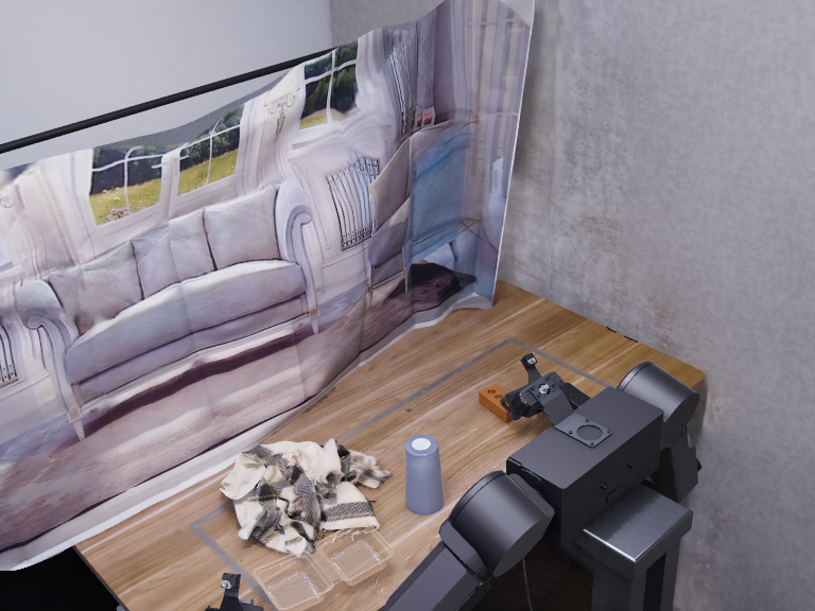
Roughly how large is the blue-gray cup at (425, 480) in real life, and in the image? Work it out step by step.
Physical size ≈ 17.8 cm
Edge pixels: (425, 434), (425, 515)
Apparent size = 515 − 434 = 81 px
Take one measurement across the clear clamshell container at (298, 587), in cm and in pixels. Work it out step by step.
Physical size ≈ 26.1 cm
Edge pixels: (267, 594), (386, 540)
Apparent size = √((386 − 267)² + (594 − 540)²) = 131 px
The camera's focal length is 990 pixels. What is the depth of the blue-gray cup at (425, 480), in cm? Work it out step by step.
Distance from the camera = focal length × physical size ÷ apparent size = 990 × 17.8 ÷ 81 = 217.6 cm
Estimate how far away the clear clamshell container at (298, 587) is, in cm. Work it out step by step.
Distance from the camera = focal length × physical size ÷ apparent size = 990 × 26.1 ÷ 131 = 197.2 cm
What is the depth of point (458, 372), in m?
2.624
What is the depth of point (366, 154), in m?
2.359
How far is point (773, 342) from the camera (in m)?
2.387
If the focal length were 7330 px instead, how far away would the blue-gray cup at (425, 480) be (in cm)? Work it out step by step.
Distance from the camera = focal length × physical size ÷ apparent size = 7330 × 17.8 ÷ 81 = 1610.8 cm
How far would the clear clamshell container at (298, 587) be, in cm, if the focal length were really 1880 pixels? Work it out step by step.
Distance from the camera = focal length × physical size ÷ apparent size = 1880 × 26.1 ÷ 131 = 374.6 cm
